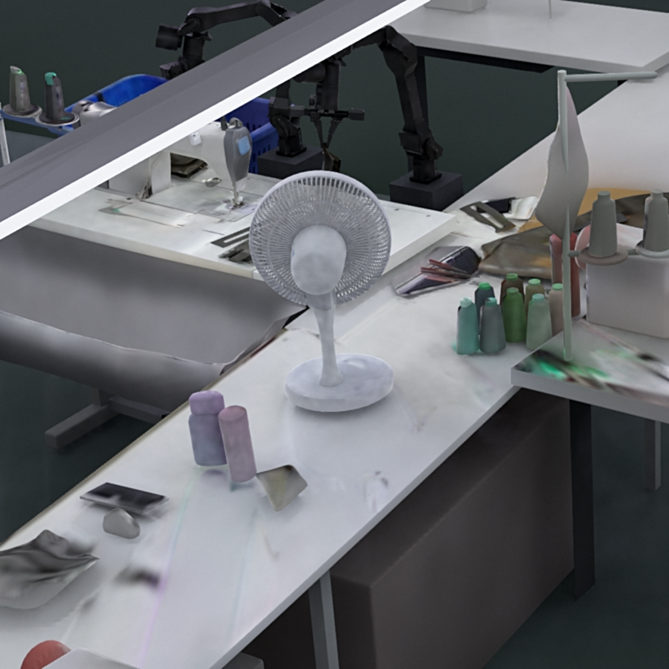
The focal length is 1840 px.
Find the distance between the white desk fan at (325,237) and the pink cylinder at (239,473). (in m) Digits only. 0.50
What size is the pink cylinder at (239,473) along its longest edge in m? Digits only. 0.16
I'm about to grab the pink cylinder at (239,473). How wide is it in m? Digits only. 0.06
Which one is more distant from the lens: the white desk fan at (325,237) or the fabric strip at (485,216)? fabric strip
